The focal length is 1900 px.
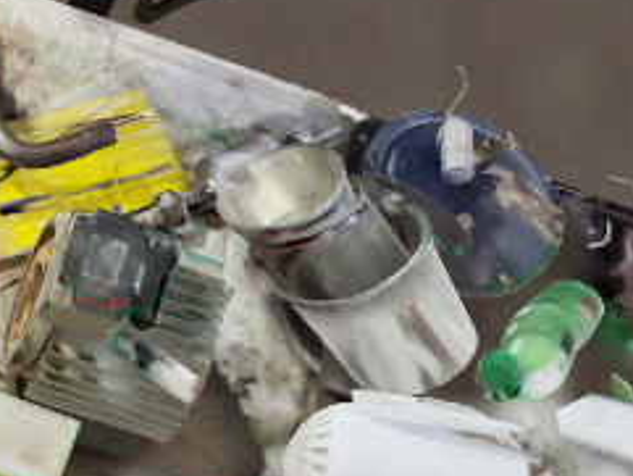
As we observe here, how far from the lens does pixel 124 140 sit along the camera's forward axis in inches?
59.78

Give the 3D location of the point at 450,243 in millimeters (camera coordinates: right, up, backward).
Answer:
(106, -4, -1517)

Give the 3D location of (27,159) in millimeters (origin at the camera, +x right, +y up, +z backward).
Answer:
(-218, 59, -1423)

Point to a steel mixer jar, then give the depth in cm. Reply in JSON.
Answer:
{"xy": [337, 272], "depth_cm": 145.1}

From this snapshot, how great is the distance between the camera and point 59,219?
1342mm

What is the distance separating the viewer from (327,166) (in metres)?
1.498

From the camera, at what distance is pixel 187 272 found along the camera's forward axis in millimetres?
1351

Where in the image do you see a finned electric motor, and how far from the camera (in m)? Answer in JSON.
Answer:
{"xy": [124, 330], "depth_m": 1.301}

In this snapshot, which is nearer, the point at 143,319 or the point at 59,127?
the point at 143,319

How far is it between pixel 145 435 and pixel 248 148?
10.51 inches

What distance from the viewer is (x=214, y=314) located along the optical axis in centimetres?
134.5

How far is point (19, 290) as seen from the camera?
1.411 meters

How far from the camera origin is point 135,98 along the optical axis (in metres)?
1.540

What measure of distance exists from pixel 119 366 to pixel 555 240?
0.447 meters

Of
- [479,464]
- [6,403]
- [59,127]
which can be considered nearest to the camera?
[6,403]

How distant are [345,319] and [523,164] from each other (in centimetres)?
26.5

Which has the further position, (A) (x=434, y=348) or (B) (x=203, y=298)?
(A) (x=434, y=348)

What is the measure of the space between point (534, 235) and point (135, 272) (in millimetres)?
418

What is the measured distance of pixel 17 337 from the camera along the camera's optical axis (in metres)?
1.370
